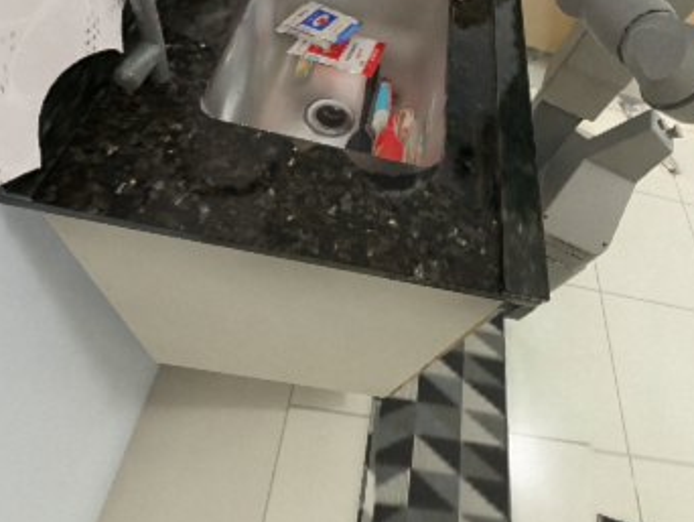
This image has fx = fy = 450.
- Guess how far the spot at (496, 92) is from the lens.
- 652 millimetres
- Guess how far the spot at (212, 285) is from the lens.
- 656 millimetres
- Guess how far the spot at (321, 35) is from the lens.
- 831 millimetres
